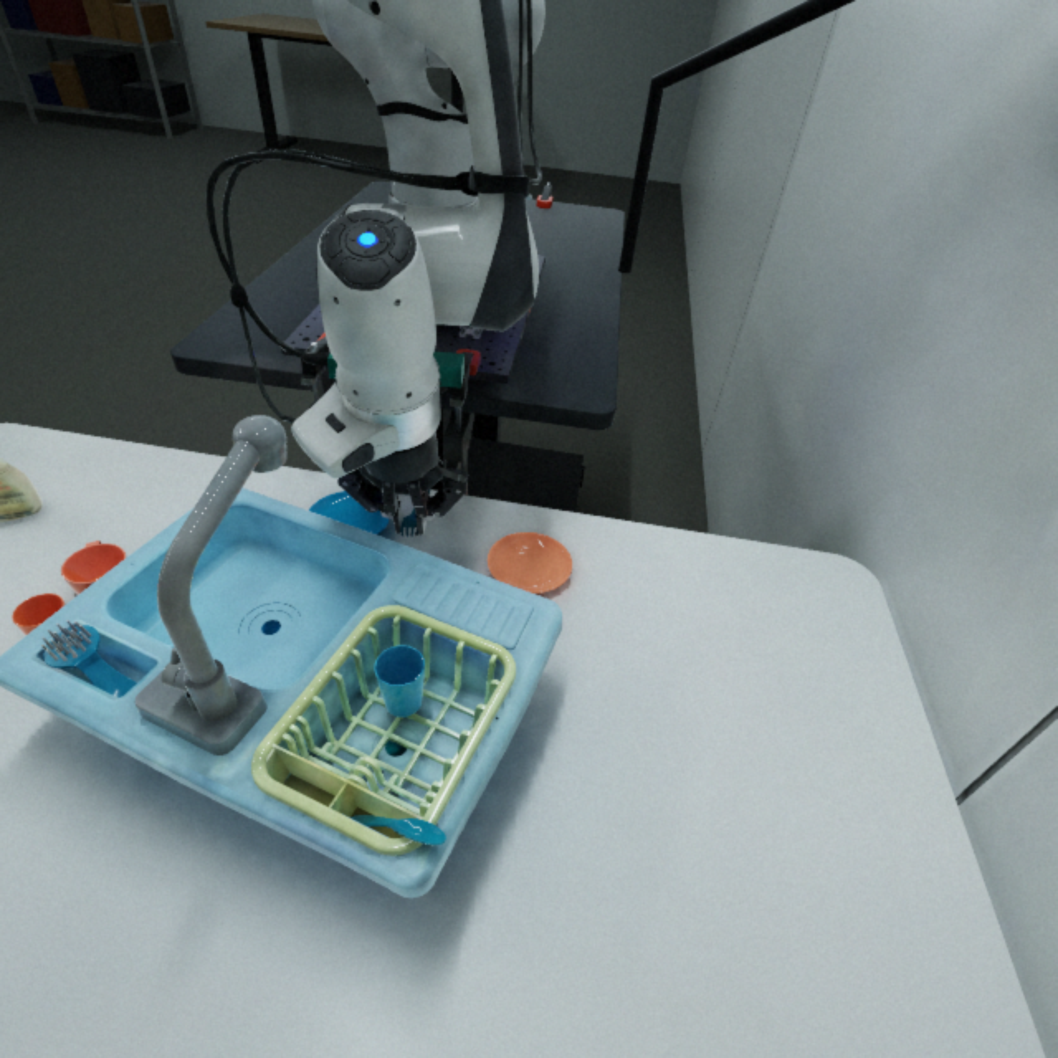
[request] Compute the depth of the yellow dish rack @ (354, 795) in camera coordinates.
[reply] Approx. 45.8 cm
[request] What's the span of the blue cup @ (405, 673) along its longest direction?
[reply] Approx. 6.1 cm
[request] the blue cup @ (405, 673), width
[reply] Approx. 3.5 cm
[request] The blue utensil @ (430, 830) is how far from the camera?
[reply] Approx. 41.5 cm
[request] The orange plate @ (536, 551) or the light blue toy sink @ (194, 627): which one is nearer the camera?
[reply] The light blue toy sink
